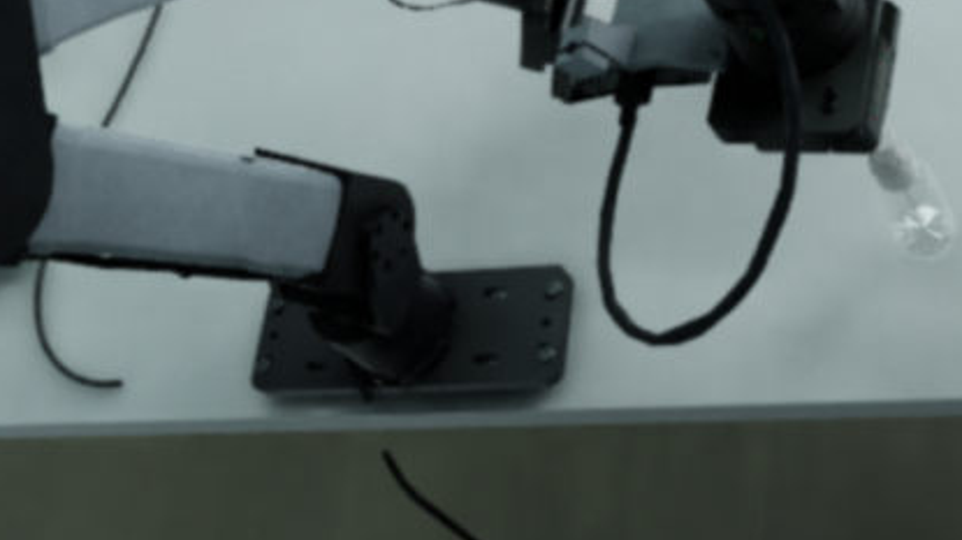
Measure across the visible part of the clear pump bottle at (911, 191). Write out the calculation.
Physical size ≈ 3.2 cm
Edges: (879, 208), (936, 179)
Apparent size = sqrt((936 - 879)^2 + (208 - 179)^2) = 64 px
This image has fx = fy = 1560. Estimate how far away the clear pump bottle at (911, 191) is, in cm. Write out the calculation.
Distance = focal length * physical size / apparent size = 1560 * 3.2 / 64 = 78.0 cm
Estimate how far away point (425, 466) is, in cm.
171.2
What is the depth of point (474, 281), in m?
0.905
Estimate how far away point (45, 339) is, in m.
1.021
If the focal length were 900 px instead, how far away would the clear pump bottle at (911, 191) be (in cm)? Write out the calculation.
Distance = focal length * physical size / apparent size = 900 * 3.2 / 64 = 45.0 cm
